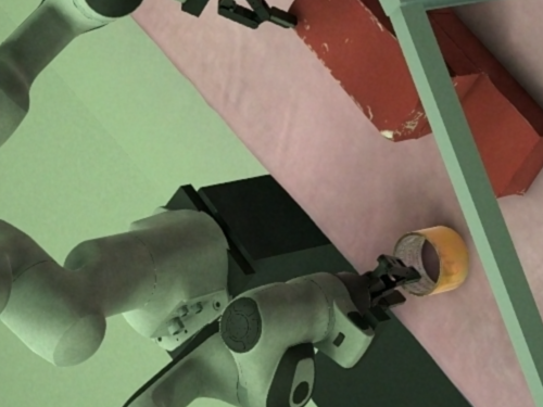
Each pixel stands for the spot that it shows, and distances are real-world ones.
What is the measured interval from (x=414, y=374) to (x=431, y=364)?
1.65 inches

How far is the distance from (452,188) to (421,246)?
101 mm

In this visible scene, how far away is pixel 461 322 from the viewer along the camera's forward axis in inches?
180.68

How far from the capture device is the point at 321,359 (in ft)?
18.098

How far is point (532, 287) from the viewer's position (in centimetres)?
450.0

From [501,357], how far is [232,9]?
594 millimetres

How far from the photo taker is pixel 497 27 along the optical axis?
176.40 inches

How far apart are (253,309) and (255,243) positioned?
21.77 inches

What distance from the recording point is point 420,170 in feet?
15.093

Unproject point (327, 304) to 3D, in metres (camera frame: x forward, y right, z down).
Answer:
(4.387, 0.073, 0.131)

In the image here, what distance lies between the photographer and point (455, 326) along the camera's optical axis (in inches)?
180.95

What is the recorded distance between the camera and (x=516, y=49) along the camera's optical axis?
14.650 feet

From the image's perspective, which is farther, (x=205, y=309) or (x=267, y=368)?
(x=205, y=309)

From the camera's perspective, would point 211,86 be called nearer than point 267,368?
No

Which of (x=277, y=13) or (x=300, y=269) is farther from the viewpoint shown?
(x=300, y=269)

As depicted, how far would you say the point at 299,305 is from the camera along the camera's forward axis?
434.8cm

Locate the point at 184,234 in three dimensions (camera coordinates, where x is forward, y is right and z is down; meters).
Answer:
(4.803, -0.124, 0.045)
